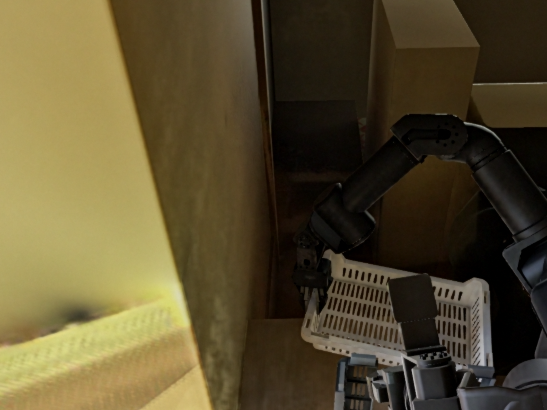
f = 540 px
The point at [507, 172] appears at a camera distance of 975 mm.
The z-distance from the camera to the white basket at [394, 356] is 1159 mm.
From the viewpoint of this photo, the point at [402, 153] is 1046 mm away.
